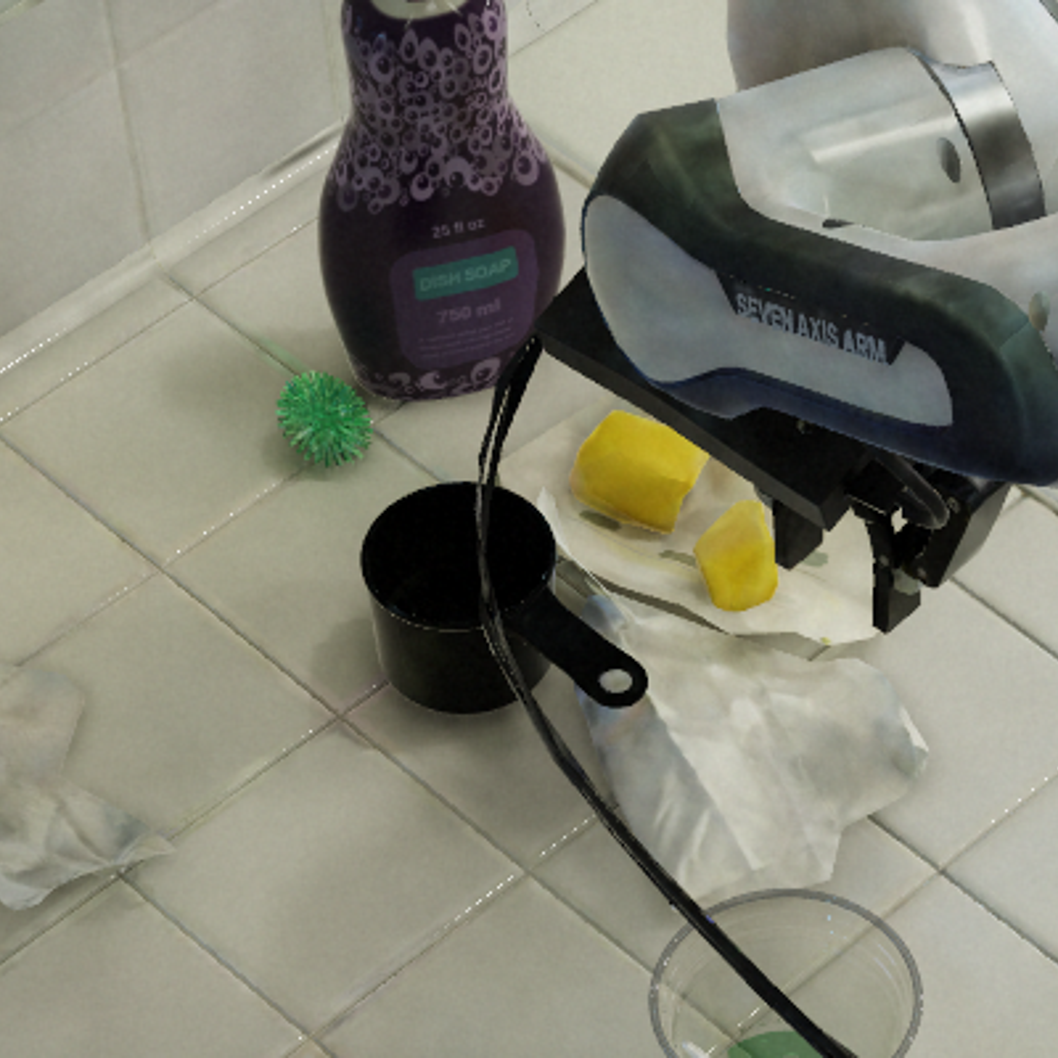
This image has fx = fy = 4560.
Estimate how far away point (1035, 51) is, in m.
1.45
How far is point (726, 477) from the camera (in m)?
1.88
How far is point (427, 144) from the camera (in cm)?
182.2
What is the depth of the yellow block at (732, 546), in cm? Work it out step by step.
Actual span ≈ 4.0 cm
Endpoints: (723, 513), (750, 607)
Apparent span = √((750 − 723)² + (607 − 513)²) = 98 px
Distance from the camera = focal length × actual span ÷ apparent span = 4560 × 4.0 ÷ 98 = 186.1 cm
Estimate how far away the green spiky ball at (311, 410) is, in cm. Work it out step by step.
Actual span ≈ 3.6 cm
Endpoints: (285, 391), (356, 444)
Apparent span = √((356 − 285)² + (444 − 391)²) = 89 px
Distance from the camera = focal length × actual span ÷ apparent span = 4560 × 3.6 ÷ 89 = 184.4 cm
